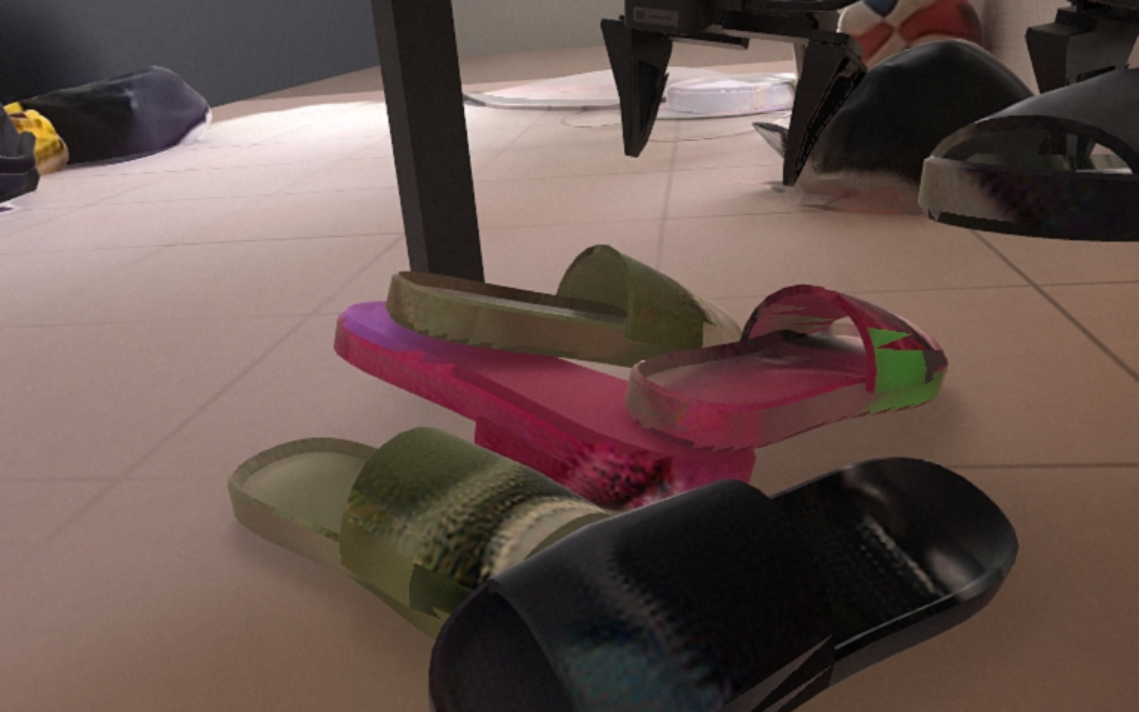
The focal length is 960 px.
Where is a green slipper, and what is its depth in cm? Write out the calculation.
Location: (623, 304)
Edges: (391, 275), (736, 322)
Size in pixels = √((736 - 391)² + (322 - 275)²) = 348 px
Physical size ≈ 21.0 cm
Depth = focal length · physical size / size in pixels = 960 · 21.0 / 348 = 57.9 cm
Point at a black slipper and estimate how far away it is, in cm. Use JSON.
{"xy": [605, 632], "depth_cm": 30.2}
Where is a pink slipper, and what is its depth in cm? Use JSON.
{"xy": [714, 386], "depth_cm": 47.2}
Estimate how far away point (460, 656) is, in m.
0.323
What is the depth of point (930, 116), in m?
0.982
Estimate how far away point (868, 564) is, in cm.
37.6
